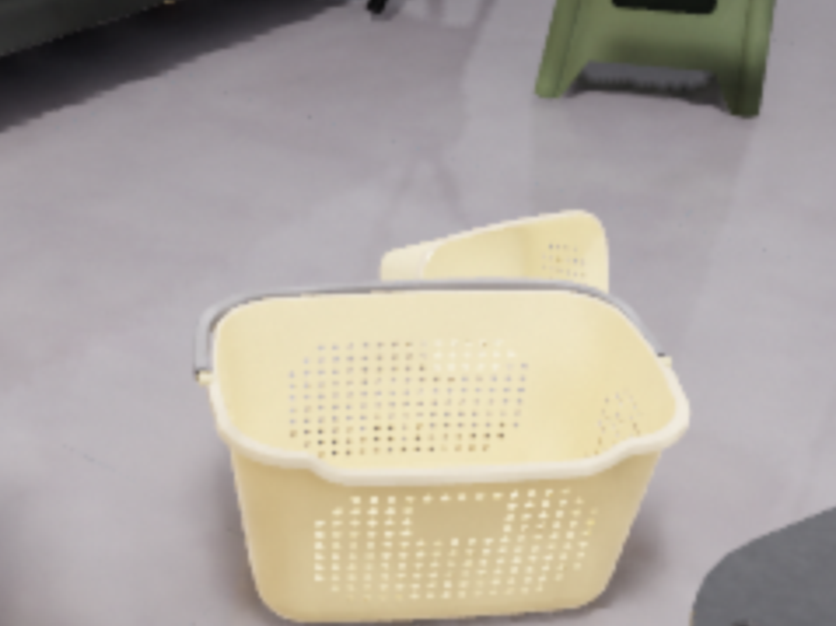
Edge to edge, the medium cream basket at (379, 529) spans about 0.30 metres.
